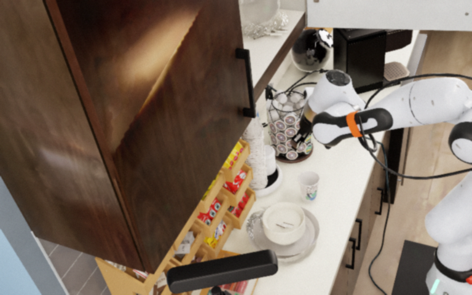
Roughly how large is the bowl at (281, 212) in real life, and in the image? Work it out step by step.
Real size ≈ 16.0 cm
Edges: (283, 202), (283, 245)
Apparent size = 245 − 202 = 43 px
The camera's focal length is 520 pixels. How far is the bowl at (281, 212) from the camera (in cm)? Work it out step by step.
Distance from the camera = focal length × real size ÷ apparent size = 520 × 16.0 ÷ 43 = 193.5 cm
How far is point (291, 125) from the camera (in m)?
2.111
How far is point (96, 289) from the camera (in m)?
1.574
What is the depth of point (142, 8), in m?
0.922
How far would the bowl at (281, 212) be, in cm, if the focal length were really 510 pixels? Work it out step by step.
Distance from the camera = focal length × real size ÷ apparent size = 510 × 16.0 ÷ 43 = 189.8 cm
